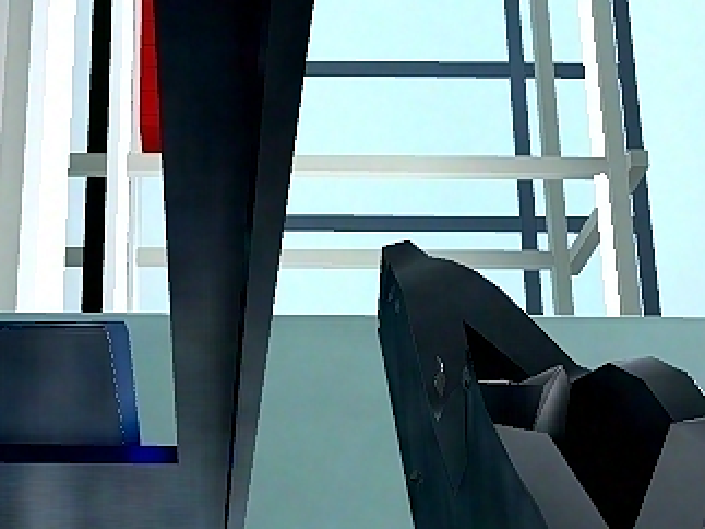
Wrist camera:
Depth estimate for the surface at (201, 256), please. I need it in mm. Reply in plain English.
Seen from the camera, the surface at (201, 256) lies at a depth of 84 millimetres.

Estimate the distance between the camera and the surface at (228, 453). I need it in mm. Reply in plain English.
Along the camera's viewing axis, the surface at (228, 453) is 125 millimetres out.

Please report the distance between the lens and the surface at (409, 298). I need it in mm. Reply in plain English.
From the lens, the surface at (409, 298) is about 78 millimetres away.

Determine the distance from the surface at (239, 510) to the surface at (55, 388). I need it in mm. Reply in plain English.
Between the surface at (239, 510) and the surface at (55, 388), the distance is 22 millimetres.

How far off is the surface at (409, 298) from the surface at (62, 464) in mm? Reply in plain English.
The real-world distance between the surface at (62, 464) and the surface at (409, 298) is approximately 58 millimetres.

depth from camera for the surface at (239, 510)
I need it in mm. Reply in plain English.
The camera depth at the surface at (239, 510) is 127 millimetres.

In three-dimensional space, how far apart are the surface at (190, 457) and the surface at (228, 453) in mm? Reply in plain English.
As the crow flies, the surface at (190, 457) to the surface at (228, 453) is 3 millimetres.

